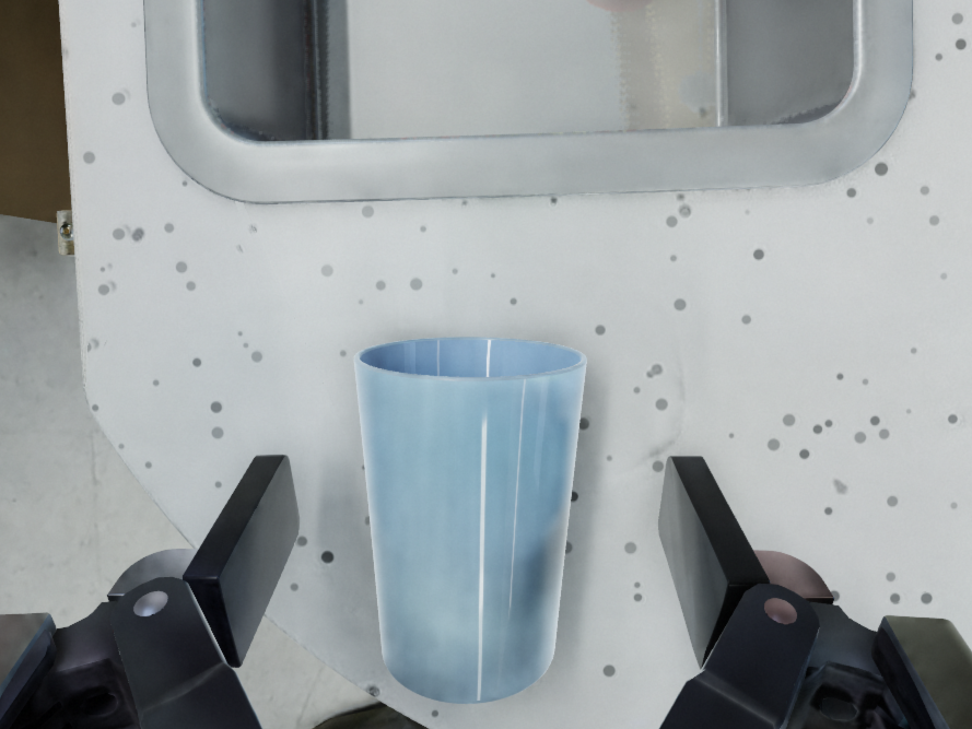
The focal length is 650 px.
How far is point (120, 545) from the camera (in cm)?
74.0
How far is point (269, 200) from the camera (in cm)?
15.9
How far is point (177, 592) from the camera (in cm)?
10.0
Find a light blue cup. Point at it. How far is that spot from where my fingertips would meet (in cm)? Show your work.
Where the fingertips would meet: pixel (478, 461), depth ~ 15.5 cm
Light blue cup: pixel (501, 454), depth ~ 11.6 cm
Forward = object depth - fingertip depth = 11.6 - 15.5 = -3.9 cm
Right of the fingertips ~ 0.5 cm
Down from the fingertips ~ -1.0 cm
Straight-line distance = sqrt(forward**2 + right**2 + down**2) = sqrt((-3.9)**2 + 0.5**2 + (-1.0)**2) = 4.1 cm
